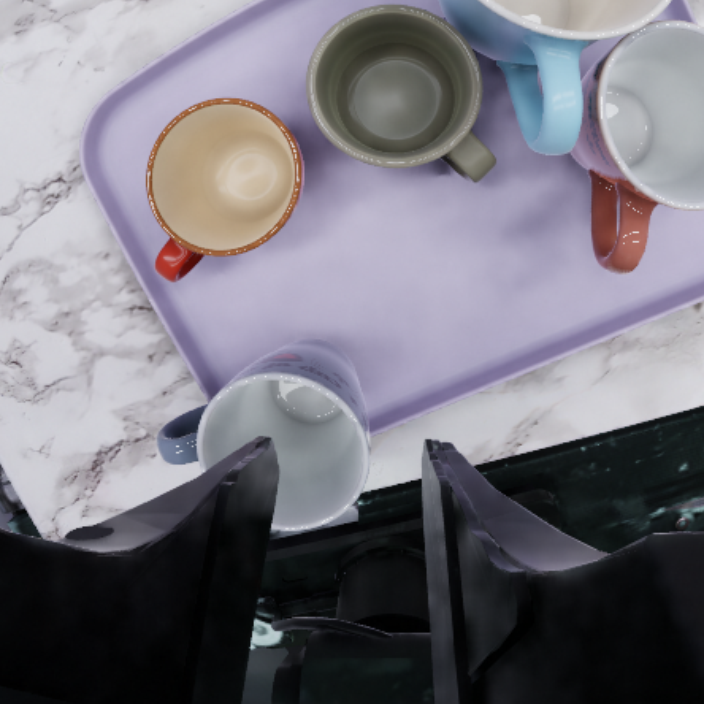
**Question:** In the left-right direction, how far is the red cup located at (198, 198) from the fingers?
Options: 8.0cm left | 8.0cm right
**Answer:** 8.0cm left

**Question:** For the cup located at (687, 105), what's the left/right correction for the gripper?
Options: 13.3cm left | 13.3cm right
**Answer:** 13.3cm right

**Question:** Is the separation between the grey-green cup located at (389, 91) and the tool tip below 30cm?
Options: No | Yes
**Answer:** Yes

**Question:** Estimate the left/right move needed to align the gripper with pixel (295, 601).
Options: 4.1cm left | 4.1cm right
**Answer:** 4.1cm left

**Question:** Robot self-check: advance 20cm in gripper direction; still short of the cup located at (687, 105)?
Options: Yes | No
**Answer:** No

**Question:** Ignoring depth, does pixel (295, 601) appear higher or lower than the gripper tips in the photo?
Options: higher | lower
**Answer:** lower

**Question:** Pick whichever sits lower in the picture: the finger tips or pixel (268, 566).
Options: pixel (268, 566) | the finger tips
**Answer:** pixel (268, 566)

